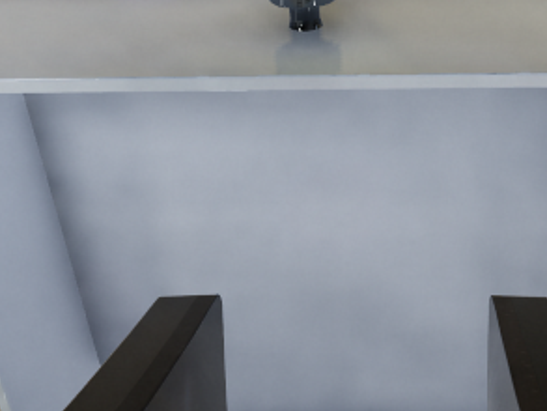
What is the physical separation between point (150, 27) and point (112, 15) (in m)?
0.01

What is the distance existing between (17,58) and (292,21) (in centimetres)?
5.1

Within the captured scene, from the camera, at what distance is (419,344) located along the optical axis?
22.2cm

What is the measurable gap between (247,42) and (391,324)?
0.11 meters

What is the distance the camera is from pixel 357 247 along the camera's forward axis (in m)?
0.20

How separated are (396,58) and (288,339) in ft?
0.40

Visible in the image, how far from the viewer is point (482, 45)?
0.426 ft

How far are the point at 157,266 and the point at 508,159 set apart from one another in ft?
0.34

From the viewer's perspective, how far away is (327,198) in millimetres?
198

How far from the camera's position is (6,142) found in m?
0.19

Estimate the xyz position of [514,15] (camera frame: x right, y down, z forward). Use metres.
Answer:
(0.049, -0.039, 0.142)

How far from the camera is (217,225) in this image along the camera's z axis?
0.682 feet

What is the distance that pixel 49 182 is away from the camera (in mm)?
208

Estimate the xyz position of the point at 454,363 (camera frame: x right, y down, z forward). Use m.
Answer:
(0.056, 0.048, 0.224)

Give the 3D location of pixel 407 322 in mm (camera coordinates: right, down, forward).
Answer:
(40, 34, 218)

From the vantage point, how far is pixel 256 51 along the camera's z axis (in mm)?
137

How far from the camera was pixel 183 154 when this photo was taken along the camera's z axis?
19.7 centimetres

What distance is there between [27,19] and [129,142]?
45 millimetres
